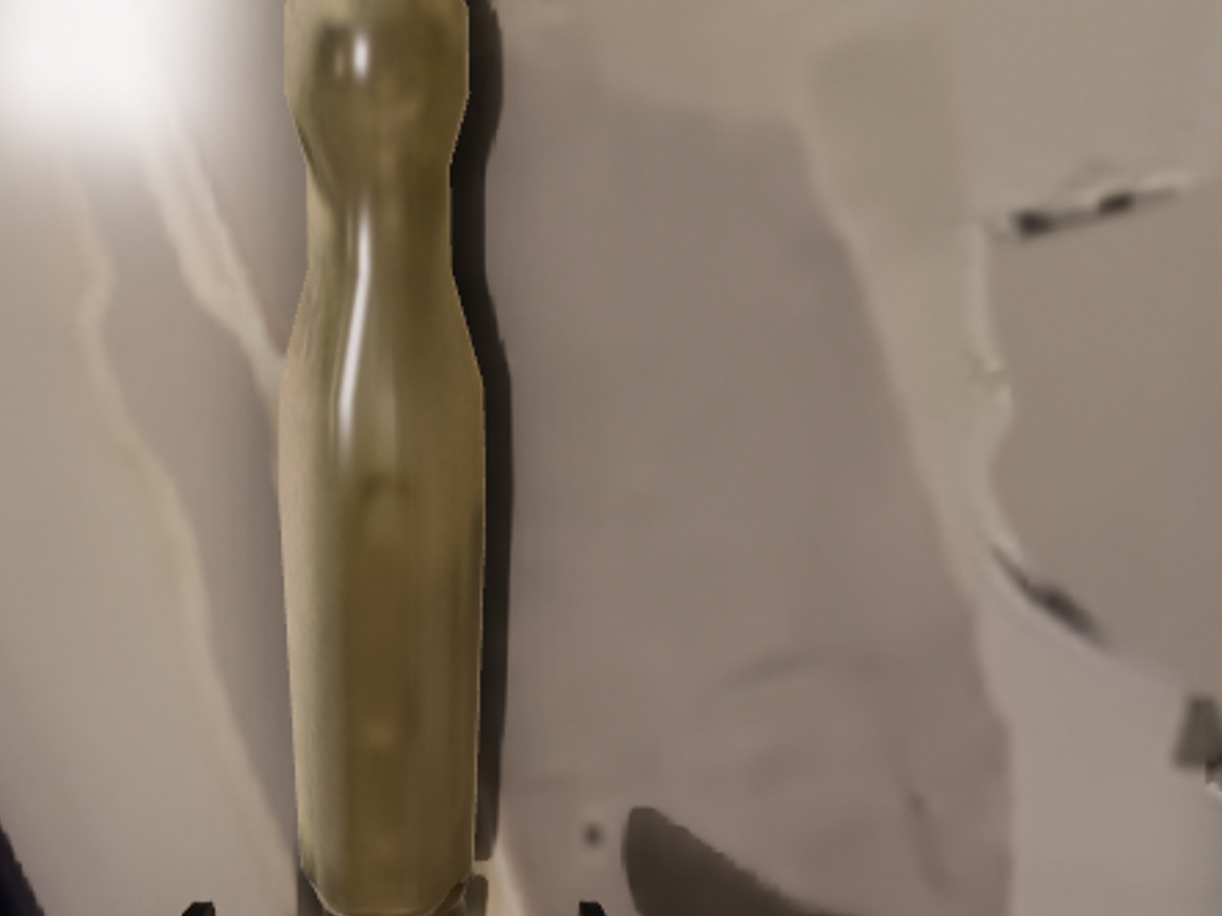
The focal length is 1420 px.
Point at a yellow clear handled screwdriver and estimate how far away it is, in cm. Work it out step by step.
Position in the image: (406, 812)
Edge pixels: (278, 495), (484, 495)
Apparent size = 484 - 278 = 206 px
Physical size ≈ 1.6 cm
Depth = focal length * physical size / apparent size = 1420 * 1.6 / 206 = 11.0 cm
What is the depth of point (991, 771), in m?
0.130
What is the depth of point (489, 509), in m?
0.124
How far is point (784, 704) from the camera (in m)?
0.128
